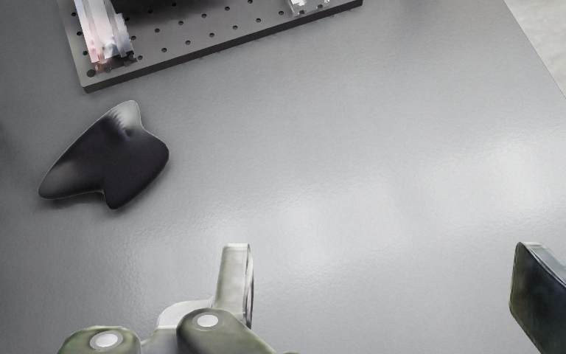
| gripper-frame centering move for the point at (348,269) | right by 0.041 m, down by 0.161 m |
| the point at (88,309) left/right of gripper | left |
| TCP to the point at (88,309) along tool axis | 0.305 m |
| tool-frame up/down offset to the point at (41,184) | down by 0.093 m |
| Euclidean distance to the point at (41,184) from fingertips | 0.434 m |
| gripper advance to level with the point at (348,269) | 0.316 m |
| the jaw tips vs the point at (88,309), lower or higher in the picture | higher |
